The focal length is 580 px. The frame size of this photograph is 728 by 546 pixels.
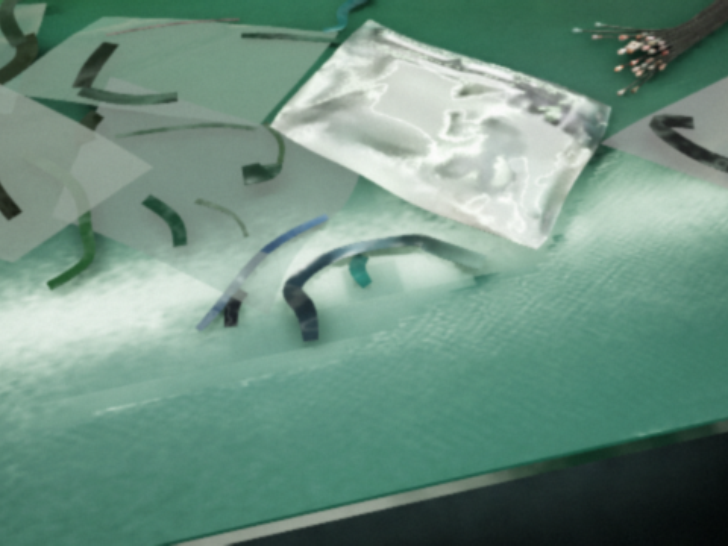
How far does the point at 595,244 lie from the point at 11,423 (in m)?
0.253

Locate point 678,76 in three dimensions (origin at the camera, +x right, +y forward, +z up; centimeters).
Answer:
(16.6, 31.5, 10.4)

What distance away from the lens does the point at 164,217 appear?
260 mm

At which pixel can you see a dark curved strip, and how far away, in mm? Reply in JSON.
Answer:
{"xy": [433, 244], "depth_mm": 257}

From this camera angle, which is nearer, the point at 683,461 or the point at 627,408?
the point at 627,408

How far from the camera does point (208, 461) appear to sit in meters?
0.210

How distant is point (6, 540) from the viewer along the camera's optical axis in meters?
0.196

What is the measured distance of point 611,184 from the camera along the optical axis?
0.910 ft

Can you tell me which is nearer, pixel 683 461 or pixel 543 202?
pixel 543 202

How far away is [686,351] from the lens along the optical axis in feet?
0.766

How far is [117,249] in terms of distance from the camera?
259 mm

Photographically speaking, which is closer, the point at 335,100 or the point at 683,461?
the point at 335,100

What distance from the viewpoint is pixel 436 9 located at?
34.7 cm

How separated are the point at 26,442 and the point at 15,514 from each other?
0.026m

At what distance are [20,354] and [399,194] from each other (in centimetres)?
17.8

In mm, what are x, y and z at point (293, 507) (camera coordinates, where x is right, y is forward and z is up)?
(-25, 203, -83)

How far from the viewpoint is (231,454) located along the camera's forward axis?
21.2 centimetres

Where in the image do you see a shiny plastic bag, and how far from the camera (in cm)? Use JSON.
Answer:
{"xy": [440, 105], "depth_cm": 29.3}

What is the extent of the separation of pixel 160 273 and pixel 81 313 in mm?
37
